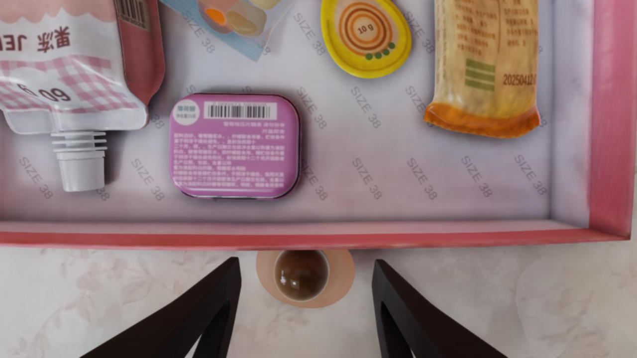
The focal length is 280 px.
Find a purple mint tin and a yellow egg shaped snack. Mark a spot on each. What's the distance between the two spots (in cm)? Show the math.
Purple mint tin: pixel (219, 159), depth ≈ 12.3 cm
Yellow egg shaped snack: pixel (372, 37), depth ≈ 12.4 cm
Gap in the image plane ≈ 8.8 cm
Depth gap = 12.4 − 12.3 = 0.1 cm
Straight-line distance = √(gap in the image plane² + depth gap²) = √(8.8² + 0.1²) = 8.8 cm
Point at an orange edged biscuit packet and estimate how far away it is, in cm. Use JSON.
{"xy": [473, 102], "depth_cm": 11.7}
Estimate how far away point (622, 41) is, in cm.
11.1
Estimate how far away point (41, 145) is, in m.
0.14
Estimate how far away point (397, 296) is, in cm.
7.9
